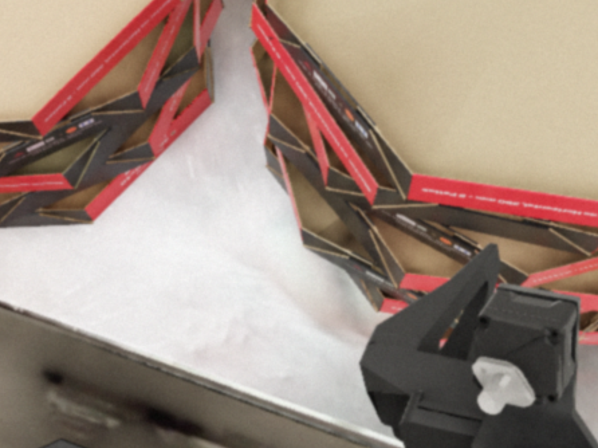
Say the depth of the spot at pixel column 44, row 274. Measure in centimetres. Roughly is fine. 122 cm
What's the distance from my viewpoint to the spot at pixel column 227, row 212, in centimetres? Roughly is fine. 122 cm
I'd like the distance from the camera to the spot at pixel column 460, row 52. Measure in centimetres. Roughly is fine. 92 cm
Can you tell me whether the spot at pixel column 133, row 136 or the spot at pixel column 306, row 230 is closer to the camera? the spot at pixel column 306, row 230
Find the depth of the spot at pixel column 27, row 65. Measure in centimetres. Roughly is fine. 106 cm
